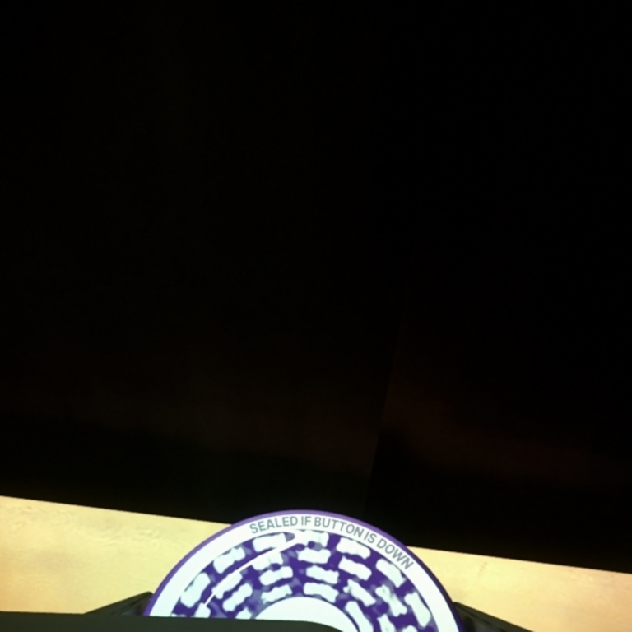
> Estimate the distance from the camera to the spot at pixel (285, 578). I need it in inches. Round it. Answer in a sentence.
The spot at pixel (285, 578) lies at roughly 5 in from the camera.
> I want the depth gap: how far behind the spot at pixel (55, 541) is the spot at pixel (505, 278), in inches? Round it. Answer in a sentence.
Behind the spot at pixel (55, 541), at a greater camera distance, sits the spot at pixel (505, 278), by 9 in.
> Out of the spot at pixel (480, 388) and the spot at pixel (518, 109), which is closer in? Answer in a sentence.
Comparing how far the spot at pixel (480, 388) and the spot at pixel (518, 109) are from the camera, the nearer is the spot at pixel (518, 109).
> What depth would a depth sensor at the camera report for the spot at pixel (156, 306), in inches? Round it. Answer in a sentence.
The distance from the camera to the spot at pixel (156, 306) is 24 in.
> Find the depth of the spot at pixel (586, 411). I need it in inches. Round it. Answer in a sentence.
In this image, the depth of the spot at pixel (586, 411) is roughly 25 in.
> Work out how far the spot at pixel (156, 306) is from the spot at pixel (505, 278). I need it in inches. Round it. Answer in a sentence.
The spot at pixel (156, 306) and the spot at pixel (505, 278) are 12 in apart.
